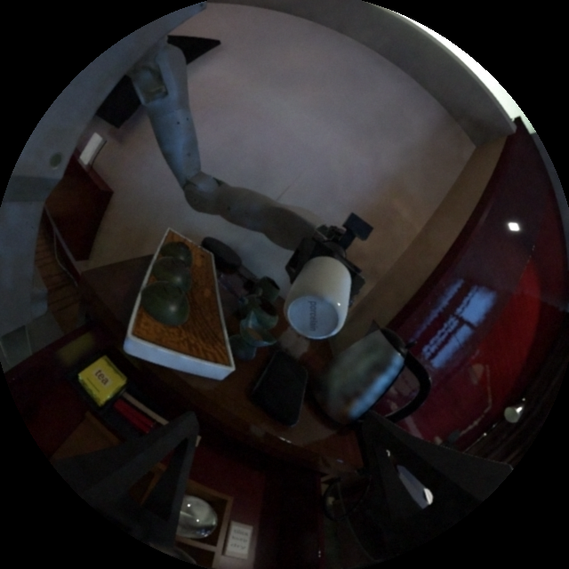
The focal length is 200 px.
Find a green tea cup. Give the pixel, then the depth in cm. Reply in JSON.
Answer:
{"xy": [155, 299], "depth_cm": 22.4}

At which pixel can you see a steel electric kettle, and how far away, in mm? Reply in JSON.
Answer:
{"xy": [335, 382], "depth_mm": 350}

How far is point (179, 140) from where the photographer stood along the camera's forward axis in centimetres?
37.8

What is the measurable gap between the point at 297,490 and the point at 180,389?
33.2cm

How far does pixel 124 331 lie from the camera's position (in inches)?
8.05

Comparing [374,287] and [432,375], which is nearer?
[432,375]

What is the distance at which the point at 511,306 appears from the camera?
1.531ft

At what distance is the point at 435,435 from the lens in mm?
649

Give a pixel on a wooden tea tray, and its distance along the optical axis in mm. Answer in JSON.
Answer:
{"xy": [197, 348], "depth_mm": 244}

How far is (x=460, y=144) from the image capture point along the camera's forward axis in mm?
582

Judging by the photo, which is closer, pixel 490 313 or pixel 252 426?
pixel 252 426

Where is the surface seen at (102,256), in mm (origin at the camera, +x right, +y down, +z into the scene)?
(-1025, -158, 813)

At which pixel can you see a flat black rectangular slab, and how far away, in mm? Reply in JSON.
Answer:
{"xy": [276, 381], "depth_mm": 316}

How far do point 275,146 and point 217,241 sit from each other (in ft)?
1.447

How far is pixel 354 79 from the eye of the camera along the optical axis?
55.4cm

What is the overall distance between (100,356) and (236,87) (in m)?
1.094

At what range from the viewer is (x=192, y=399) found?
0.738 feet

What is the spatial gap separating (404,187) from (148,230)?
1148 millimetres

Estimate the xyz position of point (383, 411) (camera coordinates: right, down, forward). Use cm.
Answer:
(36.7, 46.9, 58.7)

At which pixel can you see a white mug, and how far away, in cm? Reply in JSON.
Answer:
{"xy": [310, 316], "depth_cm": 22.5}

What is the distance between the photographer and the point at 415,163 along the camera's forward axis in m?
0.647

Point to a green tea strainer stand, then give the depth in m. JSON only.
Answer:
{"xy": [251, 327], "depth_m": 0.363}

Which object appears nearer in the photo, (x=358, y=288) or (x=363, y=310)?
(x=358, y=288)
